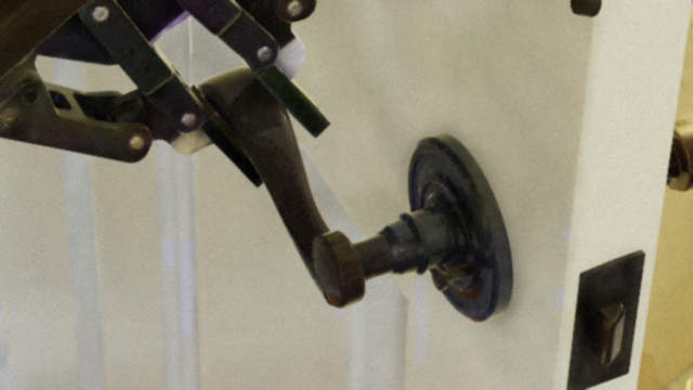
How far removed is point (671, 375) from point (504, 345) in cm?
109.9

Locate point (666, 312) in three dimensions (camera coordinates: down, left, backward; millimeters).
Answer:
(86, -234, -1856)

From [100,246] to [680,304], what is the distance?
0.646 m

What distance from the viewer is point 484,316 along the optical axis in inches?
33.47

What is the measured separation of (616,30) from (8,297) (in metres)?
0.941

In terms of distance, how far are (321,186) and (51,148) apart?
40.2cm

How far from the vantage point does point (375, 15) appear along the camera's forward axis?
0.879 m

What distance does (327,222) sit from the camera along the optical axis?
101.1cm

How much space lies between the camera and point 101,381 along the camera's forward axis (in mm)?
1475

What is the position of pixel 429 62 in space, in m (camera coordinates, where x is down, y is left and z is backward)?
(-0.044, -0.028, -0.846)

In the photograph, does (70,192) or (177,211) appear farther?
(70,192)

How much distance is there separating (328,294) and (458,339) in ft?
0.242

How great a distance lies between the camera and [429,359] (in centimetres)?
93.0

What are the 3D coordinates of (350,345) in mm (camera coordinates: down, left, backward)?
(60, -2, -1010)

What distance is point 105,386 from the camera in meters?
1.432

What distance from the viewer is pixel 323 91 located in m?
0.951

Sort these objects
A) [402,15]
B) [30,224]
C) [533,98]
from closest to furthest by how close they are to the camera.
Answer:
1. [533,98]
2. [402,15]
3. [30,224]

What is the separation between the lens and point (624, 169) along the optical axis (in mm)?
775

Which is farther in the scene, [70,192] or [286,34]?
[70,192]

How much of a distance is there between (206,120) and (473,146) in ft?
0.309

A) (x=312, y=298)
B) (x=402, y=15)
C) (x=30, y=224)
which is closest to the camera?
(x=402, y=15)

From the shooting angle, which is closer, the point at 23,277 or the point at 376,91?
the point at 376,91

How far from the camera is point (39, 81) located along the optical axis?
2.703 feet
